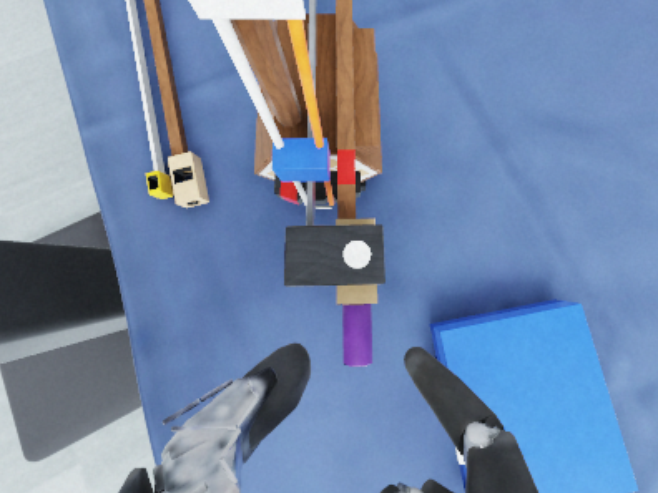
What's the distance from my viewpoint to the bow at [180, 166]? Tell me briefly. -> Estimated at 9.2 inches.
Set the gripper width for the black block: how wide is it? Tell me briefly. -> About 0.9 inches across.
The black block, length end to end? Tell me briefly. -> Maybe 1.6 inches.
